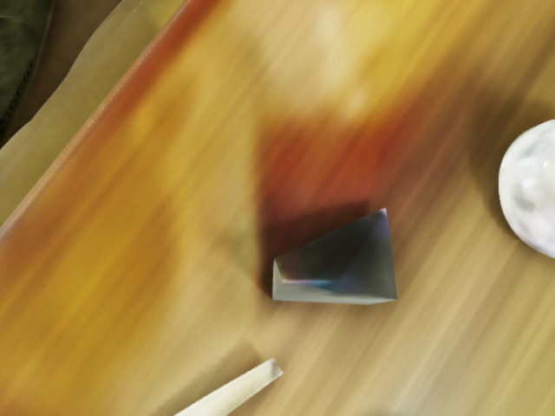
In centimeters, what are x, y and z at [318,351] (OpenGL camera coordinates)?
(2.1, -7.2, -61.5)

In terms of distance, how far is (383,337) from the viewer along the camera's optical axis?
2.049 feet

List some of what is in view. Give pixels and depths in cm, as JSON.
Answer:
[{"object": "black angular block", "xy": [358, 264], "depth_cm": 59.2}]

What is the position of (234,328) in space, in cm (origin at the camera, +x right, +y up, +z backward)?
(-2.1, -6.0, -60.9)

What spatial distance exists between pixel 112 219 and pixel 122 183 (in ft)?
0.07

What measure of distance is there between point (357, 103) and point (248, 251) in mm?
103

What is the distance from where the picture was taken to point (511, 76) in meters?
0.68

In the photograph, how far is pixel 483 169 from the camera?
662 millimetres

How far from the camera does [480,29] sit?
26.94 inches

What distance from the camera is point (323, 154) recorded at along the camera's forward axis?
0.64 meters

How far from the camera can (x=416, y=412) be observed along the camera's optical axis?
2.027 feet

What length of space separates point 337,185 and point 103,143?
4.82 inches

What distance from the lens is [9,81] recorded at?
1.15 metres

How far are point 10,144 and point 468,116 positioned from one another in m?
0.45

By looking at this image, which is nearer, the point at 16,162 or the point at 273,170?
the point at 273,170

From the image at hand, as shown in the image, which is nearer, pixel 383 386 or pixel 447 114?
pixel 383 386

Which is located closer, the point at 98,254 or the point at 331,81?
the point at 98,254

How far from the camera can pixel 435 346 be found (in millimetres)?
629
